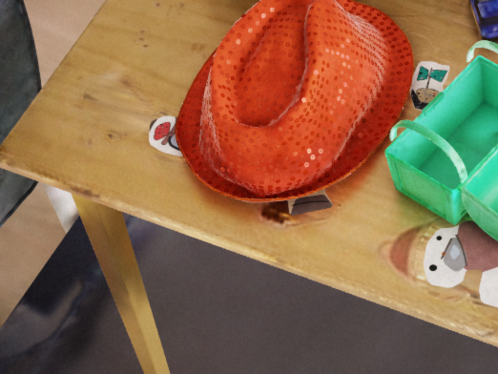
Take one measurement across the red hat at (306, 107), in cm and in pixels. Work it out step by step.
Real span ≈ 17.3 cm
Opposite edges: (219, 44), (371, 154)
Span in pixels = √((371 − 219)² + (154 − 44)²) = 188 px
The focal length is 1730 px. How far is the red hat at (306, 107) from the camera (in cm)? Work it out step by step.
Distance from the camera = focal length × real span / span in pixels = 1730 × 17.3 / 188 = 159.2 cm
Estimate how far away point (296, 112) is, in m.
1.532
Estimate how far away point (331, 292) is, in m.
2.134
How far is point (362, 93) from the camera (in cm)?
158.2
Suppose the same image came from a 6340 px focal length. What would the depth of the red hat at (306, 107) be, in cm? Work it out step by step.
Distance from the camera = focal length × real span / span in pixels = 6340 × 17.3 / 188 = 583.4 cm
